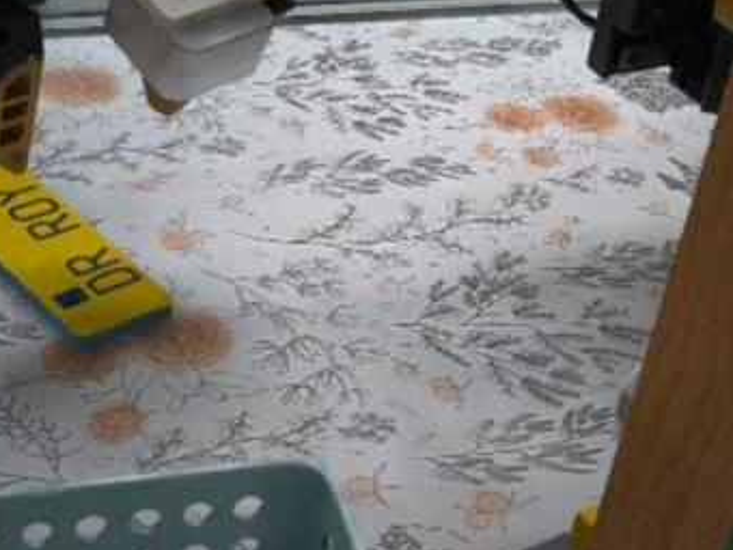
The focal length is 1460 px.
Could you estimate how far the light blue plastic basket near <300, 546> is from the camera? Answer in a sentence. The estimated depth of the light blue plastic basket near <300, 546> from the camera is 0.422 meters.
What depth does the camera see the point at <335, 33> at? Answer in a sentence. The point at <335, 33> is at a depth of 0.814 meters.
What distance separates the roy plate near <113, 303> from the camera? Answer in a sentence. The roy plate near <113, 303> sits 0.583 meters from the camera.
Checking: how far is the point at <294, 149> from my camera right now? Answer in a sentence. Relative to the camera, the point at <294, 149> sits at a depth of 0.708 meters.
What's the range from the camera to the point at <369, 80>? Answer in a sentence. The distance from the camera to the point at <369, 80> comes out to 0.774 meters.
